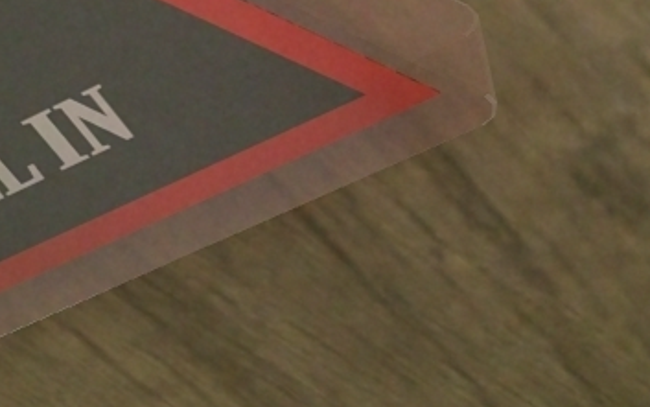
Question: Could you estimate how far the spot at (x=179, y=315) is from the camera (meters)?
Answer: 0.142 metres.

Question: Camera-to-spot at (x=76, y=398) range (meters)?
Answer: It's roughly 0.149 metres from the lens.

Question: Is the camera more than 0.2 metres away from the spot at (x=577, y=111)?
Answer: No

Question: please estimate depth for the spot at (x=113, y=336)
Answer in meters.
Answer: That's 0.144 metres.

